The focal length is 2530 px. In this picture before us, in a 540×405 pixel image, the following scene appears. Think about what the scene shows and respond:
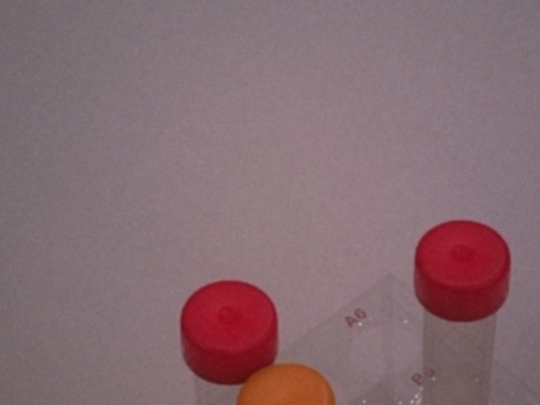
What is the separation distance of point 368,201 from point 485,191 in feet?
0.11

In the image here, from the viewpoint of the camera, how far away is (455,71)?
29.69 inches

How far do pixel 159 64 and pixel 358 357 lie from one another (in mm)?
127

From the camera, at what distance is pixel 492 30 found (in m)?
0.77

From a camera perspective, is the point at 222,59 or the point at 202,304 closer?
the point at 202,304

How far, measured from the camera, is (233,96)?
75.2 centimetres

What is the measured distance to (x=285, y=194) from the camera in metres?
0.72

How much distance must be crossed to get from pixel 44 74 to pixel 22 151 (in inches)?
1.25

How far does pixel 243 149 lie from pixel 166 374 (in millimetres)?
84

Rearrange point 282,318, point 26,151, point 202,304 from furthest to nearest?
1. point 26,151
2. point 282,318
3. point 202,304

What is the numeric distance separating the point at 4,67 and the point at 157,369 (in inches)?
4.99

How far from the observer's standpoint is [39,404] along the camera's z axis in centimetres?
68.0

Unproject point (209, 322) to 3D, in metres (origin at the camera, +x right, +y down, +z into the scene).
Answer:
(-0.013, 0.025, 0.535)

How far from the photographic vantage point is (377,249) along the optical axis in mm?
710

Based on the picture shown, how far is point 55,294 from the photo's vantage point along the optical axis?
70.5 cm

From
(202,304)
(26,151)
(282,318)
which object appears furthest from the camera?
(26,151)

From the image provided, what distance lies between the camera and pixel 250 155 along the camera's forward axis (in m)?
0.74

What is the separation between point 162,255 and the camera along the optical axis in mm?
712

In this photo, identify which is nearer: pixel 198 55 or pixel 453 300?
pixel 453 300

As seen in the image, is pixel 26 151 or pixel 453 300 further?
pixel 26 151

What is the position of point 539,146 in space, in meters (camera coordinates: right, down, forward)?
(0.078, -0.016, 0.733)

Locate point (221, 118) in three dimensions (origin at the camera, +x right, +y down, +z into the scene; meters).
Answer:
(-0.014, -0.025, 0.746)

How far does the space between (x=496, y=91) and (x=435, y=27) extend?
0.03 m
